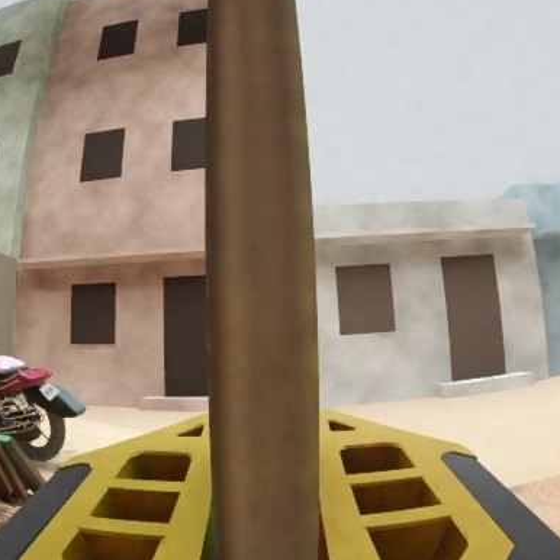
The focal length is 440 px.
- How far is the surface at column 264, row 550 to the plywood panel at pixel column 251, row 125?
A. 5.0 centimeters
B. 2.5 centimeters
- A. 5.0 centimeters
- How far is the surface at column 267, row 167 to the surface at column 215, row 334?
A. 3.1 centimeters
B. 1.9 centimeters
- B. 1.9 centimeters
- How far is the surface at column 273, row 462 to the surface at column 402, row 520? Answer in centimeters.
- 1.8 centimeters
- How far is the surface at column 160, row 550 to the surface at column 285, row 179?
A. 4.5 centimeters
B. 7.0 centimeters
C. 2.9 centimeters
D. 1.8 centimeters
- A. 4.5 centimeters
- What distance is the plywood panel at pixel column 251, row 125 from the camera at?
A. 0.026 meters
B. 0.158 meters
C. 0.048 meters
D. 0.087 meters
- C. 0.048 meters
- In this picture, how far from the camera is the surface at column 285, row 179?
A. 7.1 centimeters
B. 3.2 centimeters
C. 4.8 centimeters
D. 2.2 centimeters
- C. 4.8 centimeters
